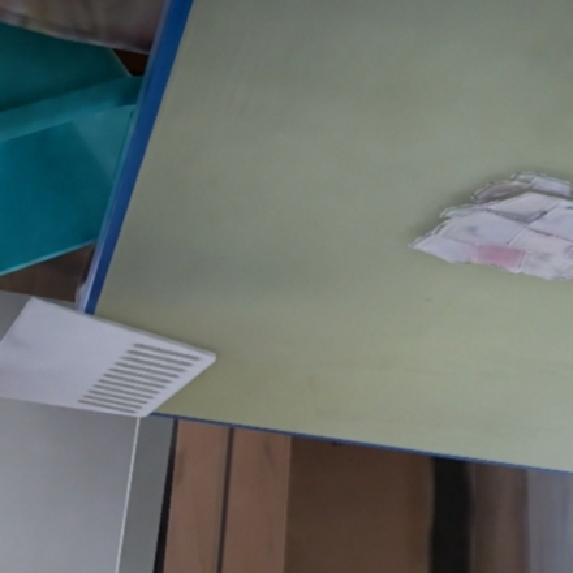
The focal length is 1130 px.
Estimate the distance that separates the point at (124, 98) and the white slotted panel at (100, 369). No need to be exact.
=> 27 cm
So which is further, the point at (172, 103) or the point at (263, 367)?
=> The point at (263, 367)
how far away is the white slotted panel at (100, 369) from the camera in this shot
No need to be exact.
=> 70 cm
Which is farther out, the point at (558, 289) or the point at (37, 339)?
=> The point at (37, 339)
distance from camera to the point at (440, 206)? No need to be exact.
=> 49 cm
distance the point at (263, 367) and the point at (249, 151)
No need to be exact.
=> 25 cm
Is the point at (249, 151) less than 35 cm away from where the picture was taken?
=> No
